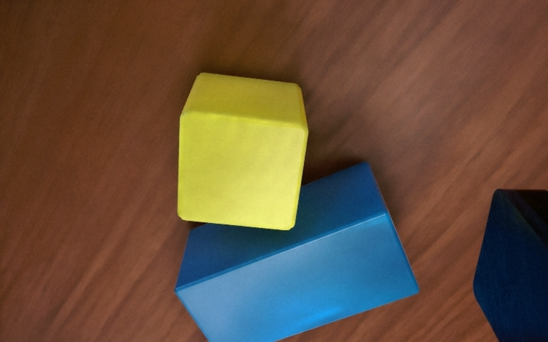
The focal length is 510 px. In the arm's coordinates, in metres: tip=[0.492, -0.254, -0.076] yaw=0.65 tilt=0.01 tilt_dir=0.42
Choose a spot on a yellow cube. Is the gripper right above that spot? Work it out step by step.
Yellow cube: at (245, 164)
Where the gripper would land: (237, 151)
Gap right in the picture ≈ 0.002 m
Gap up in the picture ≈ -0.003 m
Picture right, in the arm's axes = (cos(yaw), sin(yaw)) = (cos(0.65), sin(0.65)) = (0.796, 0.605)
Picture up, in the arm's axes = (-sin(yaw), cos(yaw)) = (-0.605, 0.796)
Move = gap right · picture right + gap up · picture up = 0.002 · (0.796, 0.605) + (-0.003) · (-0.605, 0.796) = (0.003, -0.001) m
New position = tip + move = (0.492, -0.254) + (0.003, -0.001) = (0.495, -0.255) m
Length of the move = √(0.003² + (-0.001)²) = 0.003 m
Lined up (within 0.02 m)? 0.003 < 0.02, so yes
